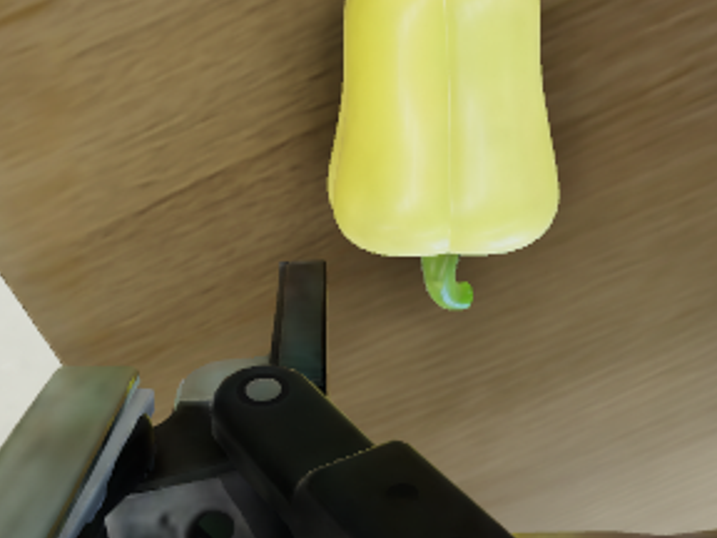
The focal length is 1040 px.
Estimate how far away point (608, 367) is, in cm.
25.7
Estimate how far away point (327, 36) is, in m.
0.224
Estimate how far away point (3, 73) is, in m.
0.227
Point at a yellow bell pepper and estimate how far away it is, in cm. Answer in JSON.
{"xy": [439, 73], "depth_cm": 19.0}
